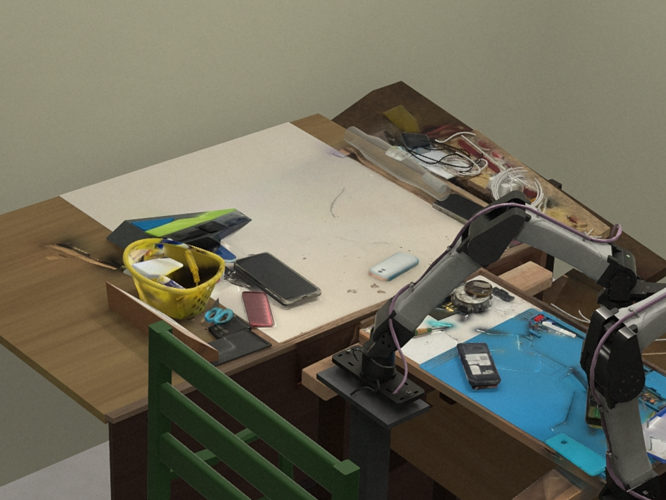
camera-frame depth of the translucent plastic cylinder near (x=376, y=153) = 455 centimetres
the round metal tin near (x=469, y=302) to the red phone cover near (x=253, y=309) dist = 44 centimetres
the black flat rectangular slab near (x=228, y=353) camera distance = 384 centimetres
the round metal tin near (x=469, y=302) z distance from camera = 406 centimetres
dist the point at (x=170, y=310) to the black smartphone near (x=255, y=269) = 24 centimetres
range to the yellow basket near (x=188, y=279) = 402 centimetres
